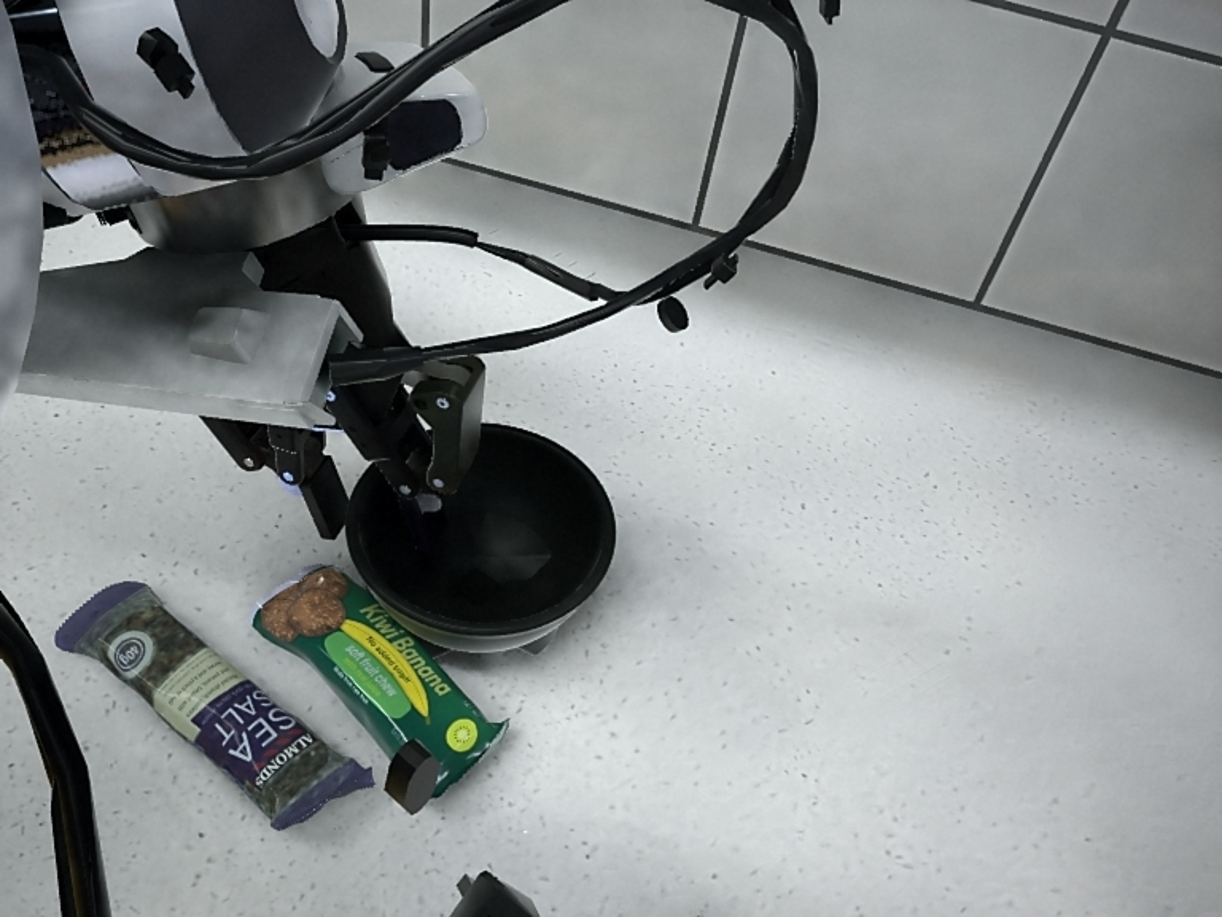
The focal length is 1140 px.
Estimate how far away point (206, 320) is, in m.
0.346
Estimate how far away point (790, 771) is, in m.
0.529
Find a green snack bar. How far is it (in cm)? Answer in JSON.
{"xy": [315, 608], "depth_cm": 52.7}
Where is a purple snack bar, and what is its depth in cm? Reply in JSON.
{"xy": [167, 653], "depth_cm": 50.4}
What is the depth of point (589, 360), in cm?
69.8
